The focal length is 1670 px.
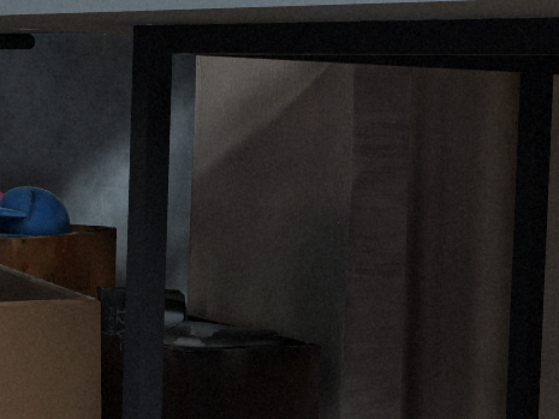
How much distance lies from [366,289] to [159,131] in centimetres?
70.2

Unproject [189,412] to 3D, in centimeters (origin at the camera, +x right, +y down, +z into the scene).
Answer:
(-12.2, 27.4, 225.9)

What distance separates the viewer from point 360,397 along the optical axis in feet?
7.87

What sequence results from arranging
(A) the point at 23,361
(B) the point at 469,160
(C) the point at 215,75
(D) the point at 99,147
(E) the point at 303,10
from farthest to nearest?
(D) the point at 99,147 > (C) the point at 215,75 > (B) the point at 469,160 > (A) the point at 23,361 > (E) the point at 303,10

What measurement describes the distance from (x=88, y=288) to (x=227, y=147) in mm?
324

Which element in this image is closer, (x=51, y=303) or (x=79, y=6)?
(x=79, y=6)

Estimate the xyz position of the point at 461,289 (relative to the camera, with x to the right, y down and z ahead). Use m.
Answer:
(0.254, 0.113, 2.349)

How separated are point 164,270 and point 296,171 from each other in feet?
2.27

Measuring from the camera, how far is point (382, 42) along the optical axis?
1481mm

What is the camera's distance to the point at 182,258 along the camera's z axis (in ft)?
9.39

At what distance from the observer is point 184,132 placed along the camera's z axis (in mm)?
2847

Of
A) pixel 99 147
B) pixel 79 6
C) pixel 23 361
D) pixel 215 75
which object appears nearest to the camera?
pixel 79 6

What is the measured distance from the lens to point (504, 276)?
2286 mm

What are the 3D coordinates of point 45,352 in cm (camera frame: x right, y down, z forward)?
(-28.0, 17.1, 200.3)

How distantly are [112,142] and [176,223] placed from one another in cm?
23.7

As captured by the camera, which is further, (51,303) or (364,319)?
(364,319)

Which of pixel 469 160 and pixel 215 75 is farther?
pixel 215 75

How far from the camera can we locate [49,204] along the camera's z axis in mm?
2682

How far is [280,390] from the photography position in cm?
234.3

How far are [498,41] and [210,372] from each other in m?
1.00

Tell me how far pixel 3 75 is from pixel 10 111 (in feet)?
0.25

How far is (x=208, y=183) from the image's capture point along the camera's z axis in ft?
8.52

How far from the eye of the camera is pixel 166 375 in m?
2.29
